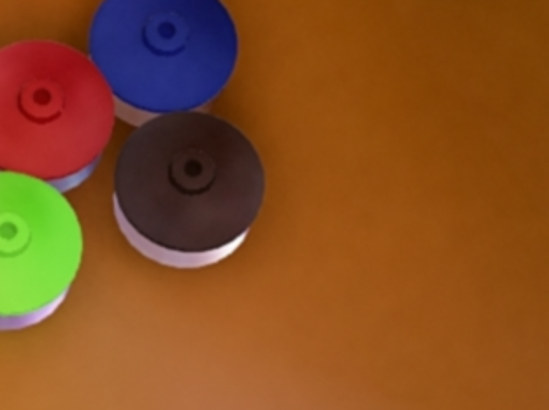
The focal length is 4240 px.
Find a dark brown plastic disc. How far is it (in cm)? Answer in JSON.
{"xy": [178, 155], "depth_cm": 68.3}
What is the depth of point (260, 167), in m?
0.69
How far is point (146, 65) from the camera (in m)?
0.69
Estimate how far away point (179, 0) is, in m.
0.70
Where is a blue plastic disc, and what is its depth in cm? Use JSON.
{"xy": [169, 30], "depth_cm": 69.3}
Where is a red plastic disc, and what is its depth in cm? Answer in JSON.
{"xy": [67, 121], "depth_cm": 68.7}
